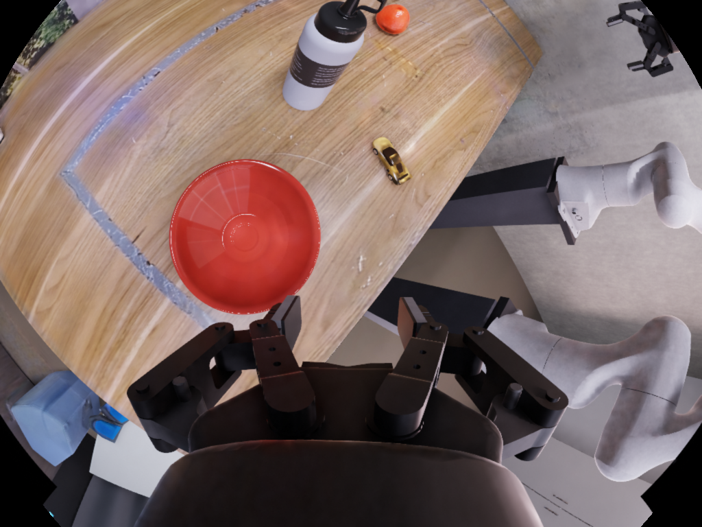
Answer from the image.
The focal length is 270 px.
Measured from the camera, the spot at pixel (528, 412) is 2.4 inches away.
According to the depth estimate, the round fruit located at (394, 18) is 12.5 inches from the camera.
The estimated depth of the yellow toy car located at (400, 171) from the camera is 14.5 inches.
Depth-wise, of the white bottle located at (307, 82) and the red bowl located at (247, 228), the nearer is the white bottle.
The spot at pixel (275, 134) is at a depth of 12.4 inches.
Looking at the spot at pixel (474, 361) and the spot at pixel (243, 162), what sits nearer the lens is the spot at pixel (474, 361).
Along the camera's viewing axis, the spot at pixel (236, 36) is 10.7 inches out.
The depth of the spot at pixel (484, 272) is 66.1 inches.
